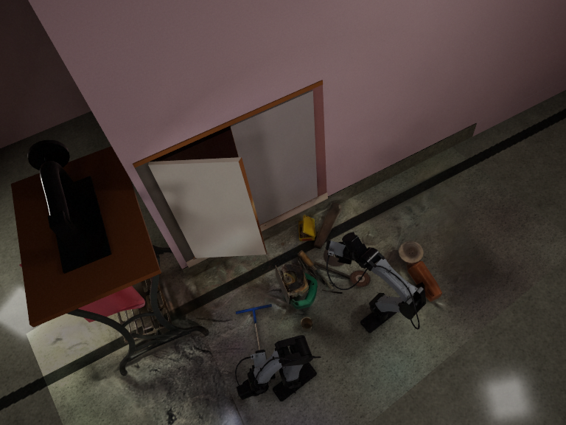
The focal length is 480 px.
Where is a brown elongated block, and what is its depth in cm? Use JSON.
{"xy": [335, 209], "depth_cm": 255.5}
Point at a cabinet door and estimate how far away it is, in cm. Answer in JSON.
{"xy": [291, 177], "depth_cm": 225.4}
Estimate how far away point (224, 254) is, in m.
2.310
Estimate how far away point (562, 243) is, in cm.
238.0
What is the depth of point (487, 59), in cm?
233.9
